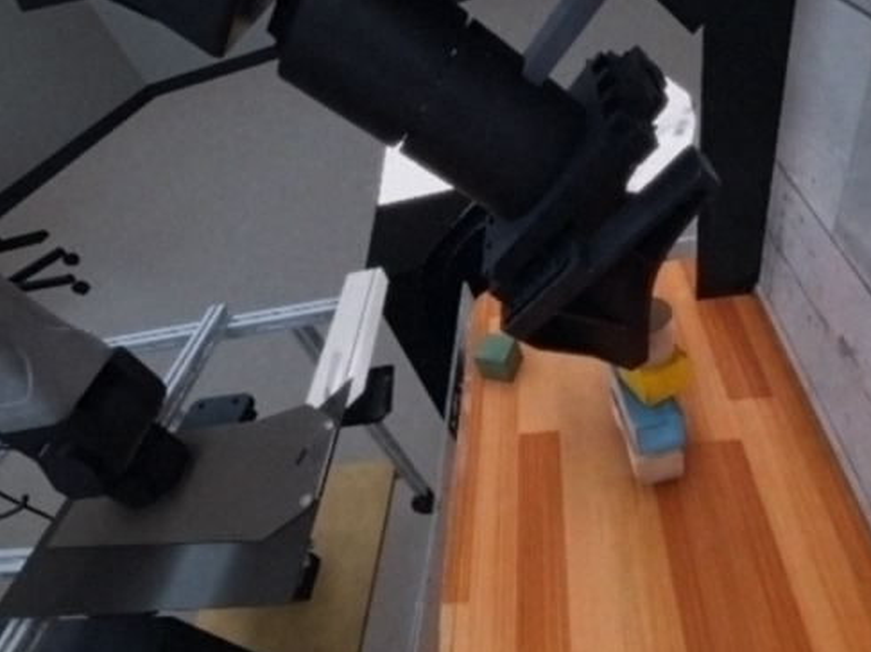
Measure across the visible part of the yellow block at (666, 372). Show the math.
Actual size ~ 3.5 cm
Endpoints: (631, 388), (687, 364)
Size in pixels = sqrt((687 - 631)**2 + (388 - 364)**2) = 61 px
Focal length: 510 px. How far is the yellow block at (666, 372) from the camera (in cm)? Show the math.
Depth = focal length * actual size / size in pixels = 510 * 3.5 / 61 = 29.3 cm
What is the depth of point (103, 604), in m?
0.358
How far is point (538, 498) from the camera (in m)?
0.349
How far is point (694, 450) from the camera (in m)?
0.342
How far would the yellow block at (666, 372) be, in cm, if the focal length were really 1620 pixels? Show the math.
Depth = focal length * actual size / size in pixels = 1620 * 3.5 / 61 = 93.0 cm
